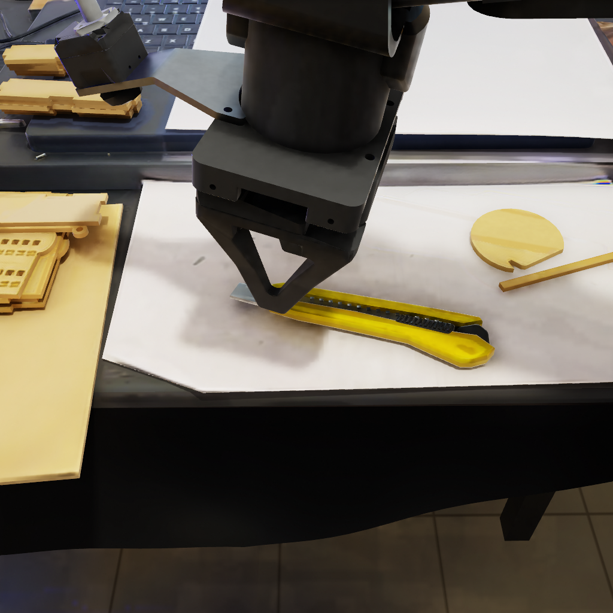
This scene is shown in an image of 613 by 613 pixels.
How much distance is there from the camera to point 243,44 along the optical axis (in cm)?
24.7

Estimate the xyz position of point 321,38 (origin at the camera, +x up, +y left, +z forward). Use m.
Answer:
(0.087, -0.005, 0.216)

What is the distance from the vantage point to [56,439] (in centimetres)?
30.5

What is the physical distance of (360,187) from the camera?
24.1cm

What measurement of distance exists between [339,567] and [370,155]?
3.081 feet

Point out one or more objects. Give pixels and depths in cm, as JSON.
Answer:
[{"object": "yellow utility knife", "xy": [469, 340], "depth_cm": 32.9}]

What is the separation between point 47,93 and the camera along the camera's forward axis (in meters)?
0.43

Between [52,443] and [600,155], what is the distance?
1.180 feet

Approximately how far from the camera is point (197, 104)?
257 millimetres

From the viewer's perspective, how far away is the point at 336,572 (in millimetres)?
1060

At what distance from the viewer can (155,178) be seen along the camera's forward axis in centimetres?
42.9

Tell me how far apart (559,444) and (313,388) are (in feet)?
0.46

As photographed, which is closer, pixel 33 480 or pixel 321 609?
pixel 33 480

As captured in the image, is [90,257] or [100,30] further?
[90,257]

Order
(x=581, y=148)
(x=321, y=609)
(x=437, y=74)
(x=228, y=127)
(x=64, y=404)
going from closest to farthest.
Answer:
1. (x=228, y=127)
2. (x=64, y=404)
3. (x=581, y=148)
4. (x=437, y=74)
5. (x=321, y=609)

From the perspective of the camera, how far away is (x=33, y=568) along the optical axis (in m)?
1.07

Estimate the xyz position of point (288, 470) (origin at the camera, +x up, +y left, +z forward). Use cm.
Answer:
(-9.2, 1.0, 37.6)

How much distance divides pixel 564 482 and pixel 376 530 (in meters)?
0.78
